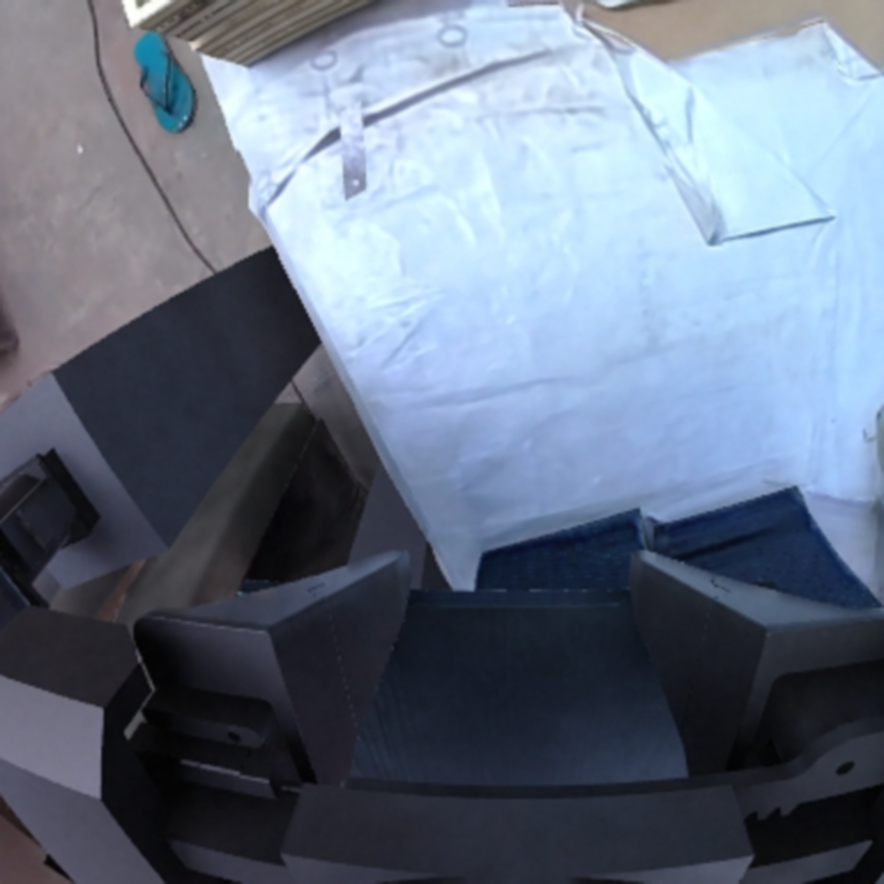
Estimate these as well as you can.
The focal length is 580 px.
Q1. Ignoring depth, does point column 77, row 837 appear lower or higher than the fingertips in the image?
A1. lower

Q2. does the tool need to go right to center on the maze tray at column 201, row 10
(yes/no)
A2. no

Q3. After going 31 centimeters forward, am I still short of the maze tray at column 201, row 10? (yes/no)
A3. no

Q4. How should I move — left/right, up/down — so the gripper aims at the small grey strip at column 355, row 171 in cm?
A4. 12.7 centimeters left, 14.6 centimeters up

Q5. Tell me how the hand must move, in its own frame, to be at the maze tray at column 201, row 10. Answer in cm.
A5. 18.7 centimeters left, 24.3 centimeters up, 17.0 centimeters forward

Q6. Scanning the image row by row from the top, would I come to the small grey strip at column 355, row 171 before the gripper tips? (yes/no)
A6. yes

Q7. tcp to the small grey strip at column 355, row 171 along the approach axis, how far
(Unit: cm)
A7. roughly 30.8 centimeters

